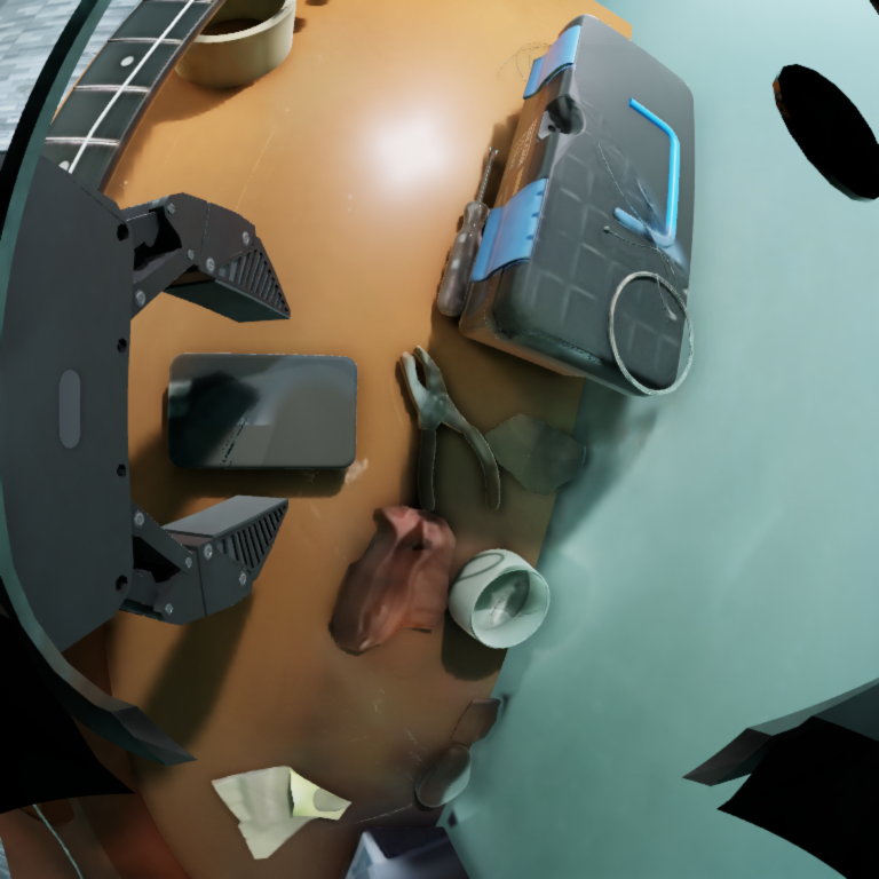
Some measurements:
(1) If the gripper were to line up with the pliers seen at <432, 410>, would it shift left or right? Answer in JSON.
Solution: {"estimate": "right"}
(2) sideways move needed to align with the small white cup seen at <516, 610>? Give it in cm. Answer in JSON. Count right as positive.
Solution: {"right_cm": 13.2}
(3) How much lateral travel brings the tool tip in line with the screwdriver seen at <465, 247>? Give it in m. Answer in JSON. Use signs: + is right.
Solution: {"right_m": 0.094}
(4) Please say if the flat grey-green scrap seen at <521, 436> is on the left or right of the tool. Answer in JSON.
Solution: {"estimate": "right"}
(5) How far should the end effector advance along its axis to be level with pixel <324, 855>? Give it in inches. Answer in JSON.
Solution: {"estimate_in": 1.2}
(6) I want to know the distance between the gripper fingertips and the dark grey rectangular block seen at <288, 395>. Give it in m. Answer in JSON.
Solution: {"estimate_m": 0.021}
